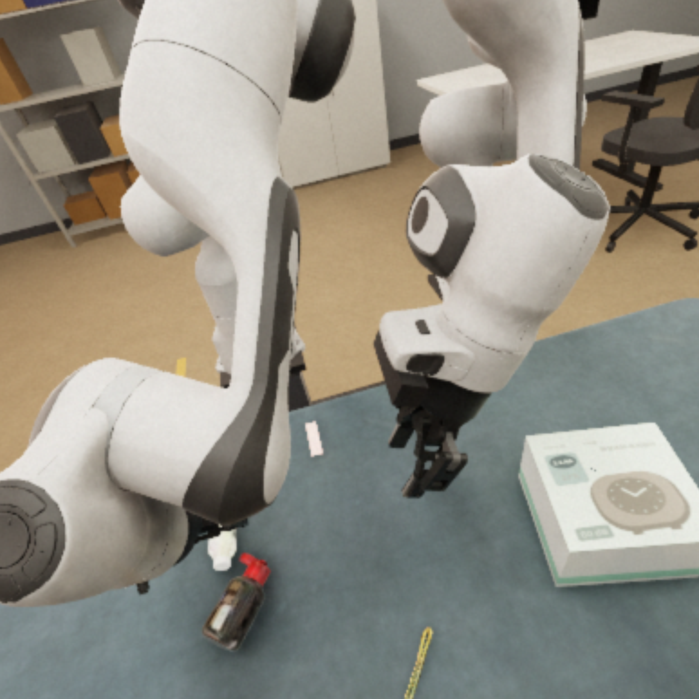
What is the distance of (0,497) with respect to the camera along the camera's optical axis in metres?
0.26

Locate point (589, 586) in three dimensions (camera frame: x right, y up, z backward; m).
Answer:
(0.286, -0.285, -0.497)

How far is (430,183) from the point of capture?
408mm

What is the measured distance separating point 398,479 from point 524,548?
0.20 metres

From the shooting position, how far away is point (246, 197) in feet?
1.04

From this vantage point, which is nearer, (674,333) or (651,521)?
(651,521)

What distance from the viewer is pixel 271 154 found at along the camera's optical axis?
0.34 m

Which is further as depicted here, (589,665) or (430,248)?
(589,665)

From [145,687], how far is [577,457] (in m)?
0.58

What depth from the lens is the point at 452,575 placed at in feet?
1.75

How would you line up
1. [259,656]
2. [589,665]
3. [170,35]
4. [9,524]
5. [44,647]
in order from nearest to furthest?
[9,524]
[170,35]
[589,665]
[259,656]
[44,647]

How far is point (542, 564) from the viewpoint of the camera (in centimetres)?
52.6

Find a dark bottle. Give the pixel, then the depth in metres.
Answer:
(242, 613), 0.497 metres

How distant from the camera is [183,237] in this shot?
0.66 m

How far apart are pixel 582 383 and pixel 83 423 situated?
732mm

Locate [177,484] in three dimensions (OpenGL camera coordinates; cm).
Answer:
(-11.8, -9.6, -30.2)

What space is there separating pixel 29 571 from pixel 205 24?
0.35 metres

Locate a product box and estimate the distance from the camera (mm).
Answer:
(625, 486), 495 mm

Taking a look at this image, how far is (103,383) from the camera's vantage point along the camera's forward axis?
1.056 ft
